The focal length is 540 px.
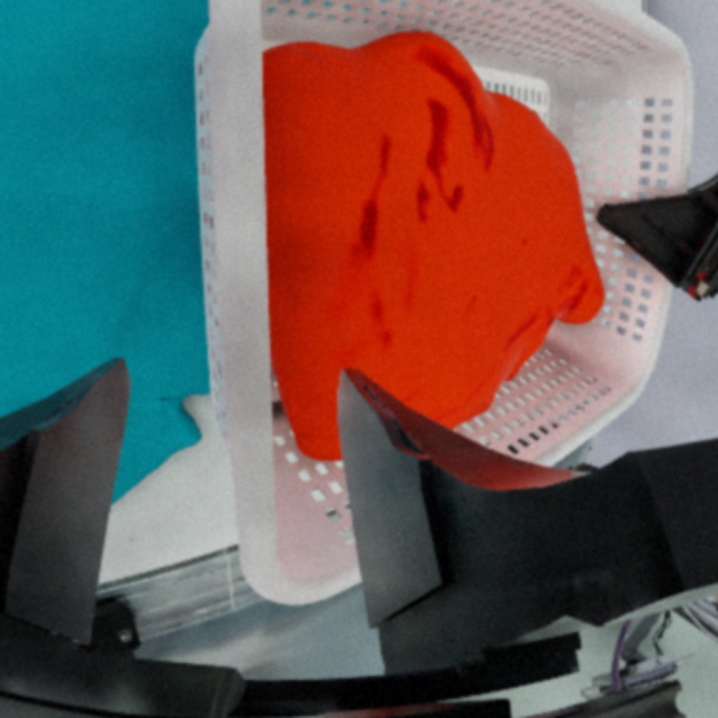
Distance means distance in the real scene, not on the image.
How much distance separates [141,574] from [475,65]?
1.624ft

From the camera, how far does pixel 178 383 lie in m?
0.364

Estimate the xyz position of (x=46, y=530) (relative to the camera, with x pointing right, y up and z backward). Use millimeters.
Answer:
(-54, -32, -81)

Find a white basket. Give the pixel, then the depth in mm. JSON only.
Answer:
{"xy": [229, 109], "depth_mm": 117}

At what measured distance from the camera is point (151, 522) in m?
0.421

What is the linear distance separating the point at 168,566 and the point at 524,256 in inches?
15.99

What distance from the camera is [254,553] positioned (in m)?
0.177

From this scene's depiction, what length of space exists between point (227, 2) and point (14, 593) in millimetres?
131

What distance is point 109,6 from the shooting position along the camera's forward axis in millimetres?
228

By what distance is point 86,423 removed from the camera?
0.340 ft

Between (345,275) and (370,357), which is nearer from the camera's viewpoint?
(345,275)

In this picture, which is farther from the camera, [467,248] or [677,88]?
[677,88]

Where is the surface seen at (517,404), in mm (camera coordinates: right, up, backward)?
(102, -30, -338)

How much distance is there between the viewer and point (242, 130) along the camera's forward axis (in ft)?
0.396

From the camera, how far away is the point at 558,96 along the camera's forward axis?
0.355 m

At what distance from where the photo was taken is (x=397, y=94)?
0.210 m

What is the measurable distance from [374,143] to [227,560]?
0.426 metres

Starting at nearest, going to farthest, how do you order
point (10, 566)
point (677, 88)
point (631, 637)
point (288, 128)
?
point (10, 566)
point (288, 128)
point (677, 88)
point (631, 637)
